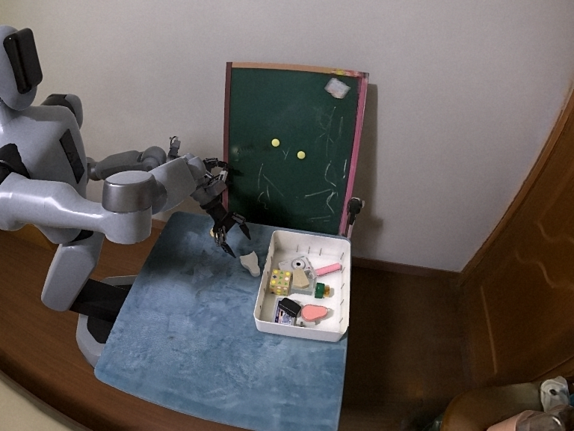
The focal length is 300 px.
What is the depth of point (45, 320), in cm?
134.0
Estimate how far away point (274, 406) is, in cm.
64.1
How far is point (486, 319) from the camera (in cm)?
135.8
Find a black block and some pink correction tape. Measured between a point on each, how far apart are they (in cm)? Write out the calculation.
Black block: at (292, 309), depth: about 78.5 cm
Pink correction tape: at (309, 313), depth: about 79.0 cm
Difference in the image plane: about 4.8 cm
Depth difference = 79.0 - 78.5 = 0.5 cm
Total distance = sqrt(difference in the image plane^2 + depth difference^2) = sqrt(4.8^2 + 0.5^2) = 4.8 cm
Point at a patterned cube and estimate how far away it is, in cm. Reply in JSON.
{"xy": [279, 282], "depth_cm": 84.6}
